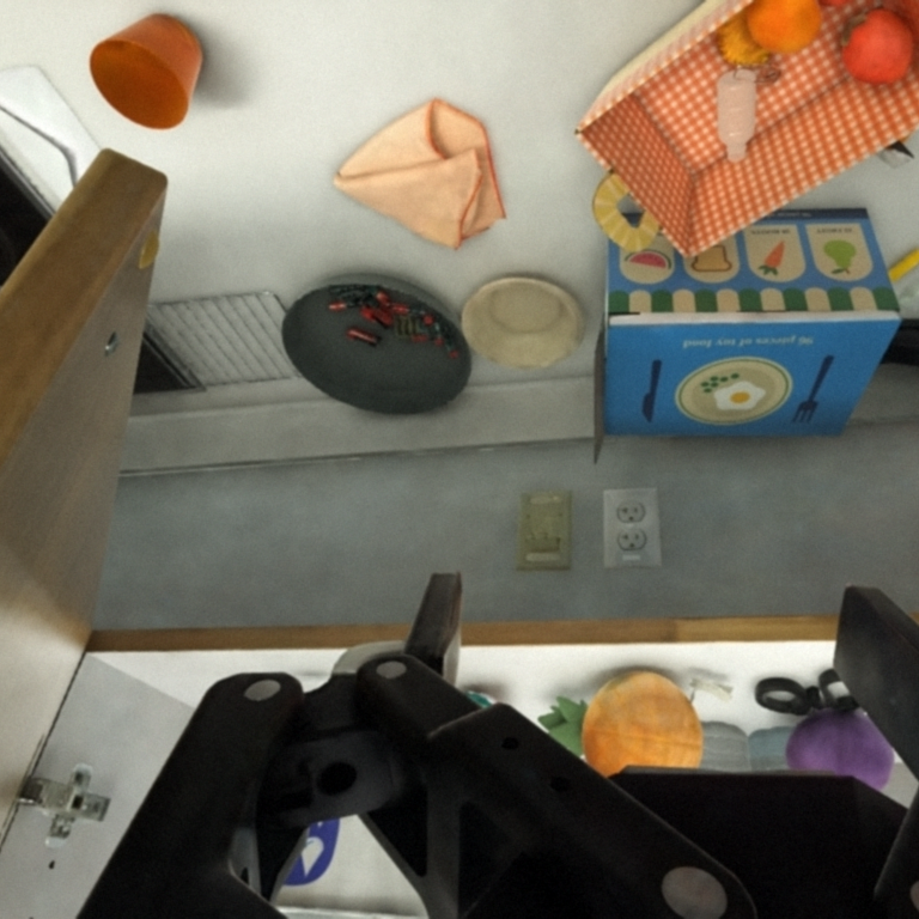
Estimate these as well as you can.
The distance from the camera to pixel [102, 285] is 182 millimetres.
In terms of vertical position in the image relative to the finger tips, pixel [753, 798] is further down.
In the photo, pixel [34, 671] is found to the left of the gripper.
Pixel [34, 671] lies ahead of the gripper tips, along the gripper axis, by 125 millimetres.
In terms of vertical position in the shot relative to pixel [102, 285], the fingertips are further down.
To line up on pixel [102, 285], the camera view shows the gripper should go up.
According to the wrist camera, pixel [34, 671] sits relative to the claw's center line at 97 millimetres down.
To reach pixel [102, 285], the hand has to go left.
